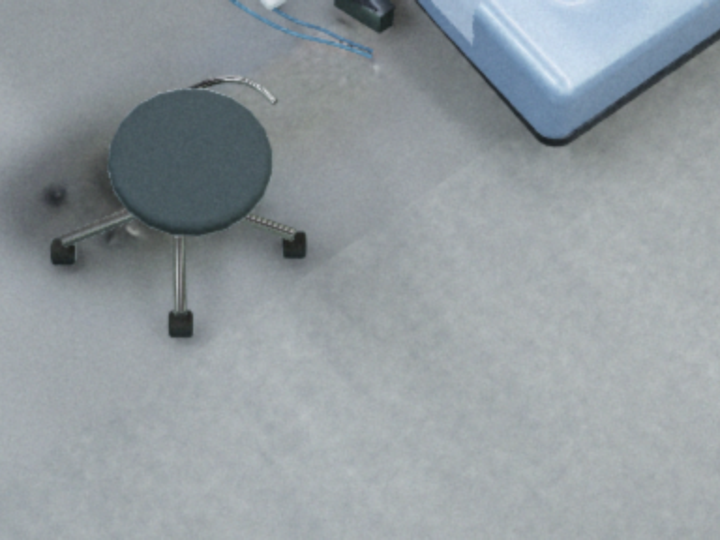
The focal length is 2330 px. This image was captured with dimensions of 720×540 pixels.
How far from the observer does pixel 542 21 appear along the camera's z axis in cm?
456.3

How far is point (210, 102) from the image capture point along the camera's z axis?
4264mm

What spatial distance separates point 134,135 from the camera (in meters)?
4.225

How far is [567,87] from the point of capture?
4.509m

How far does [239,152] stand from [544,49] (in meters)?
0.693

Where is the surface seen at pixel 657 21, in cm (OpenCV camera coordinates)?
(58.5, -48.9, 457.9)

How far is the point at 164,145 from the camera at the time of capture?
421.9 centimetres

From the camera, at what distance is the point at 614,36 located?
4555 mm

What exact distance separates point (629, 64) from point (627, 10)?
0.108 m

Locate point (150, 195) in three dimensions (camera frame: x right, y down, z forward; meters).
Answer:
(-0.374, -0.133, 4.172)

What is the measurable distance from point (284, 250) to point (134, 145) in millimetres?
508

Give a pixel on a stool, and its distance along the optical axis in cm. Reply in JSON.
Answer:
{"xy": [177, 171], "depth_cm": 419.6}

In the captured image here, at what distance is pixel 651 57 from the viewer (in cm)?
463.2

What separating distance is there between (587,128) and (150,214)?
3.295 feet

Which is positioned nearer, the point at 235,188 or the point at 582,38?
the point at 235,188

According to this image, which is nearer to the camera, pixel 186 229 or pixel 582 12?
pixel 186 229

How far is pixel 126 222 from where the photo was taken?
4.571m
